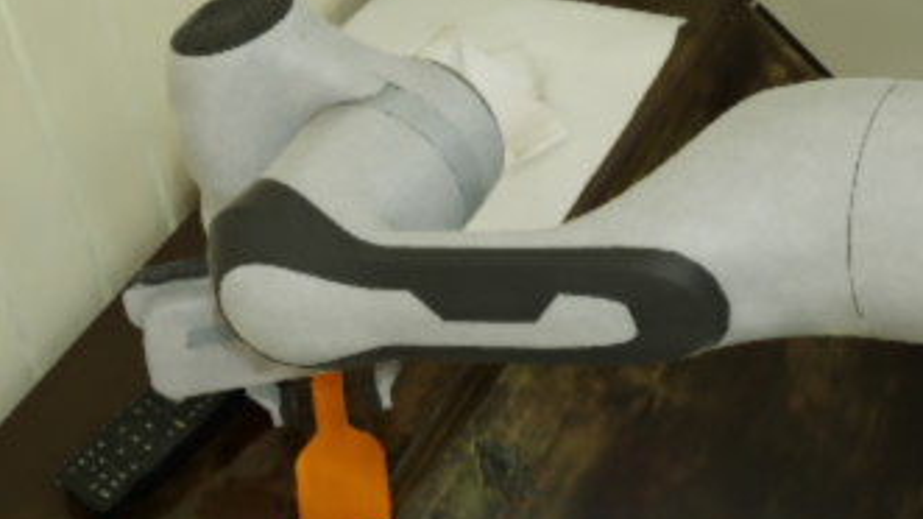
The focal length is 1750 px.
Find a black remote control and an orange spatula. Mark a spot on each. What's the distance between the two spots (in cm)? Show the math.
Black remote control: pixel (101, 464), depth ≈ 107.9 cm
Orange spatula: pixel (327, 498), depth ≈ 103.8 cm
Offset across the image ≈ 13.8 cm
Depth offset = 107.9 - 103.8 = 4.1 cm
Straight-line distance = √(offset across the image² + depth offset²) = √(13.8² + 4.1²) = 14.4 cm
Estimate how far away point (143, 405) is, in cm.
110.8
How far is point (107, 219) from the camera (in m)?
1.247
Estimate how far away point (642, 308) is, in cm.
73.7
